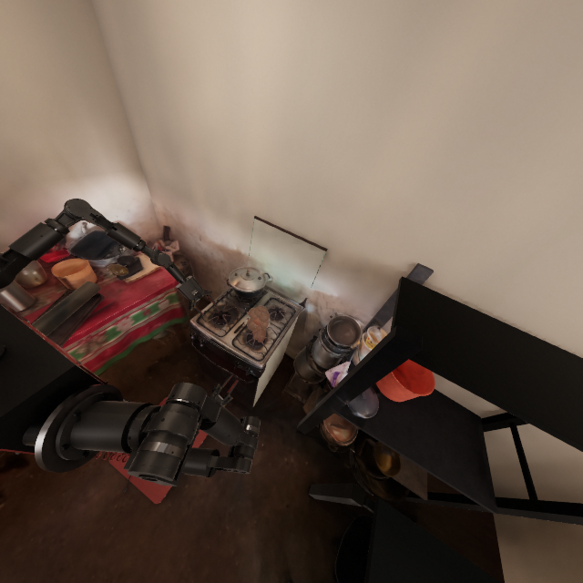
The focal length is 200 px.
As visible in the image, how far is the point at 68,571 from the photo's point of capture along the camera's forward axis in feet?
3.502

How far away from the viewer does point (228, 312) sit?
1.277 m

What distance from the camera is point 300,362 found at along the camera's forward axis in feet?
4.934

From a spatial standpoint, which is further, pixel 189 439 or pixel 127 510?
pixel 127 510

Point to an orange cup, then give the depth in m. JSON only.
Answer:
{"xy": [69, 269], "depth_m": 1.292}

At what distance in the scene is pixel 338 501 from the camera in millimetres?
1085

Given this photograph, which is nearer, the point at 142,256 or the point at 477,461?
the point at 477,461

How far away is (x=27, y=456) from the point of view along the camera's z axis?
4.299 feet

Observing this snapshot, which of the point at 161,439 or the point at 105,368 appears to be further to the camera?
the point at 105,368

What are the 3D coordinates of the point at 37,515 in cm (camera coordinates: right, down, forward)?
(-149.5, 131.8, 116.7)

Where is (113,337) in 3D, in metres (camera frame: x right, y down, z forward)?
(-1.155, 0.298, 1.285)

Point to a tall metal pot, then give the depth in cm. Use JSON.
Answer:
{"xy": [325, 357], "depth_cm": 133.9}

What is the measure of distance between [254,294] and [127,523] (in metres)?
1.591

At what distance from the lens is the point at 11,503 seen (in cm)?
117.7

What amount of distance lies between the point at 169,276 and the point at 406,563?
1955mm

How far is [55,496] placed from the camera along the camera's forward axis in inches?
48.16

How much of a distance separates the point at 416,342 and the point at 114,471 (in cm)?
204.3

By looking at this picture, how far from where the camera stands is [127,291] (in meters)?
1.334

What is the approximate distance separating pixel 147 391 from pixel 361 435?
1759 mm

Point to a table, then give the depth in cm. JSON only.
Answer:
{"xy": [124, 340], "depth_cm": 136.5}
